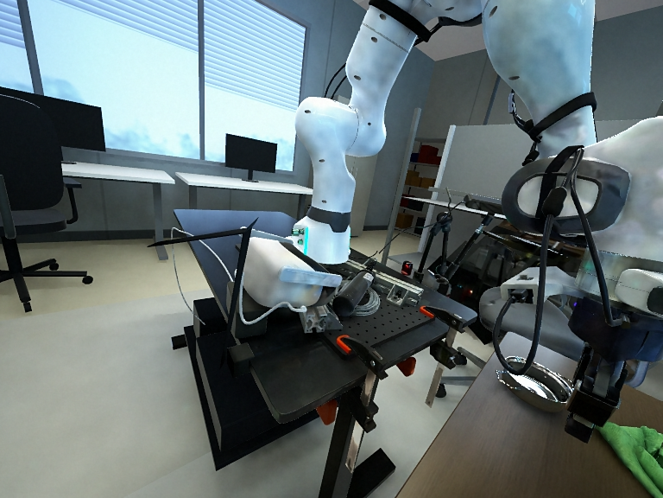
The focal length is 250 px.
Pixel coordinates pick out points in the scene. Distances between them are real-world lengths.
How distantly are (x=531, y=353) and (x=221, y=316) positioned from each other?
1180 mm

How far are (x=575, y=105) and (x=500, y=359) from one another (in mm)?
354

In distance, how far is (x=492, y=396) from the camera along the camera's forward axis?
422mm

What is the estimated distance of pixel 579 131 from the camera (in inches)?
13.58

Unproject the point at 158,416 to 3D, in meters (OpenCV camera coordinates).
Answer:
(-0.690, 0.666, 1.004)

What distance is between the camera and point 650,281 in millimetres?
227

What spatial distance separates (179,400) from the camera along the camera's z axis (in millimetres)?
1079

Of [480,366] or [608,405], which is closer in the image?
[608,405]

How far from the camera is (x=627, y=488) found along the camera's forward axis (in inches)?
12.31

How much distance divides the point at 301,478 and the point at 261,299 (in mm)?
836

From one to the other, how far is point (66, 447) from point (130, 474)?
0.859 feet

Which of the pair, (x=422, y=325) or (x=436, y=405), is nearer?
(x=422, y=325)

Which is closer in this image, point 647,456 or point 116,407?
point 647,456

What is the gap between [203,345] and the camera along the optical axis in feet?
3.411

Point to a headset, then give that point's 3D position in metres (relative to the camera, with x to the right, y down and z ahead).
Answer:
(272, 283), at (-0.098, 0.057, 0.418)

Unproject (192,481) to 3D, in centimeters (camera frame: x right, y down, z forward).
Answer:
(-45.6, 75.8, 82.4)

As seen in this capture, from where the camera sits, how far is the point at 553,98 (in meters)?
0.350

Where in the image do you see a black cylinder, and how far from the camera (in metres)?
(357, 286), 0.579 metres

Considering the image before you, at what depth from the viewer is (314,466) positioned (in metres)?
0.917
